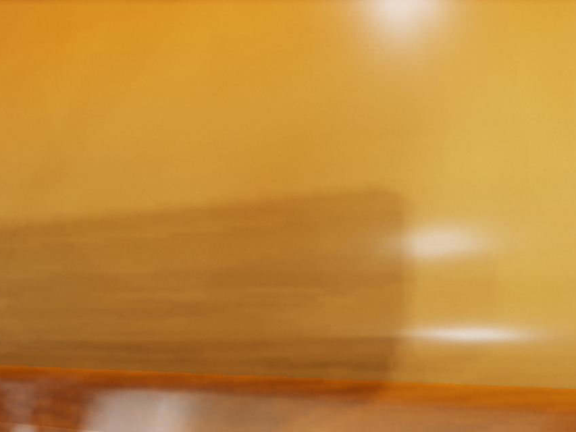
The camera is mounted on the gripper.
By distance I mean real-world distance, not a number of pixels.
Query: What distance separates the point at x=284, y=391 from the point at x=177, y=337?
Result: about 0.2 inches
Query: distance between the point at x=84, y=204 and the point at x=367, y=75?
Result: about 0.7 inches
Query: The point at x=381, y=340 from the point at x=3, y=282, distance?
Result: about 0.8 inches
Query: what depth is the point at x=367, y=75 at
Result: about 0.9 inches
